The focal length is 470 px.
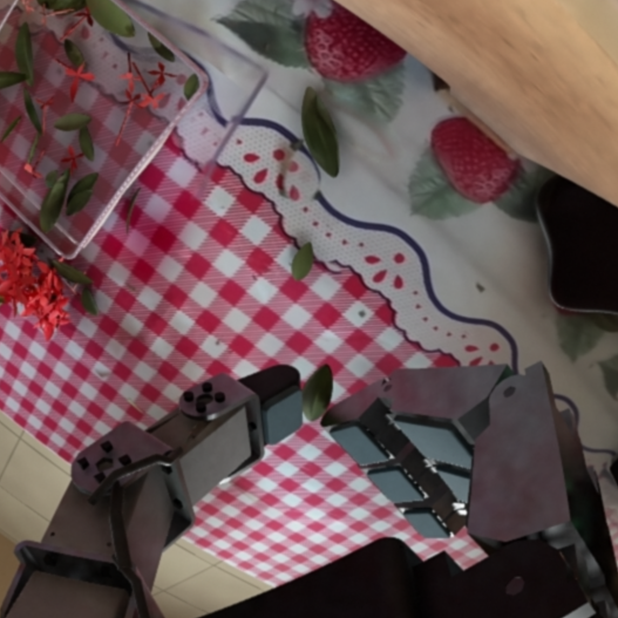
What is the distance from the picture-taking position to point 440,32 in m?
0.090

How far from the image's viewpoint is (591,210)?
174 millimetres

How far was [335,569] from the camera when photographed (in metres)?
0.097

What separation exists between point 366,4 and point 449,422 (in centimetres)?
12.5

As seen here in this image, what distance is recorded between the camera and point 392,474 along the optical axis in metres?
0.183

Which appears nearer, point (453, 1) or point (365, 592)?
point (453, 1)

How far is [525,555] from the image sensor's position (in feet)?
0.244

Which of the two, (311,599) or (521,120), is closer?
(311,599)

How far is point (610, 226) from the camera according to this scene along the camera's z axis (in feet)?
0.580

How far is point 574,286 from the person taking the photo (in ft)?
0.644

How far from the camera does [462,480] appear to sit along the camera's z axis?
153mm

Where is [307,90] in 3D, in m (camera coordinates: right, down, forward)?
(0.000, -0.090, 0.179)

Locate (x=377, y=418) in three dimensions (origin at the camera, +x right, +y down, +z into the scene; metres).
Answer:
(0.026, 0.042, 0.174)

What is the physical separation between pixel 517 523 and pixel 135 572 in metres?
0.091

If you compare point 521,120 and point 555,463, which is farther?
point 521,120

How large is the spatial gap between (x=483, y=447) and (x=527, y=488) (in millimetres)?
22

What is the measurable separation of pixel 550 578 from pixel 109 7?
0.239m
